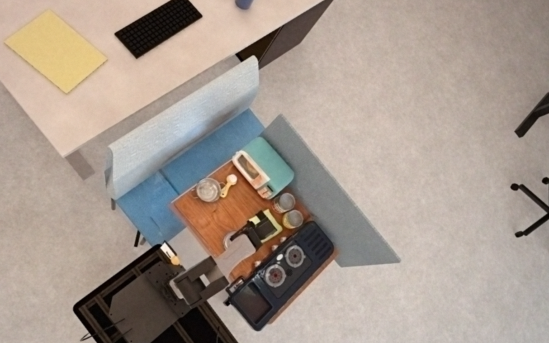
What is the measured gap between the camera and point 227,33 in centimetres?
182.2

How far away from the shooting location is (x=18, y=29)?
4.962ft

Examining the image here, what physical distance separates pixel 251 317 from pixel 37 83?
3.779 ft

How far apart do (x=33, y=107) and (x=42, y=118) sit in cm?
5.0

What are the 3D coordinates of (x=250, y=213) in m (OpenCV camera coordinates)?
(-0.094, 0.165, 1.634)

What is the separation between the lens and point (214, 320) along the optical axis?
58.79 inches

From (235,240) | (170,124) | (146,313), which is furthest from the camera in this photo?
(170,124)

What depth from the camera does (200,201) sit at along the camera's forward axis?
1.575 m

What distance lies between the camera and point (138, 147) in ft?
4.763

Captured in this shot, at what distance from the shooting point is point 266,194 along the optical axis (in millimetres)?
1597

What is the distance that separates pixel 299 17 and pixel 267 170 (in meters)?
1.085

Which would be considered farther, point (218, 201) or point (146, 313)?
point (218, 201)

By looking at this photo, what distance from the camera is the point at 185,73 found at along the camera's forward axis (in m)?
1.703

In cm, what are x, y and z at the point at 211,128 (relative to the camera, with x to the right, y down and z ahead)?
(-27.4, -18.4, 178.1)

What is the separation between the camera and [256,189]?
5.433ft

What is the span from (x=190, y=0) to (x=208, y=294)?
1.302m

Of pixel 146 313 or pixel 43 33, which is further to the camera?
pixel 43 33

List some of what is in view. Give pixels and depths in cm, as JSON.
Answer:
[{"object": "silver pot", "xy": [209, 194], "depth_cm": 159.4}, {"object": "black keyboard", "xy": [141, 34], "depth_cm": 165.9}, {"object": "tomato sauce can", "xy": [283, 201], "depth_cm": 161.6}, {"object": "yellow pineapple can", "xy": [291, 219], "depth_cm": 163.7}, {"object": "black toy stove", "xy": [268, 292], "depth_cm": 153.7}, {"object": "teal toy microwave", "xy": [272, 172], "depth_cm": 154.3}]
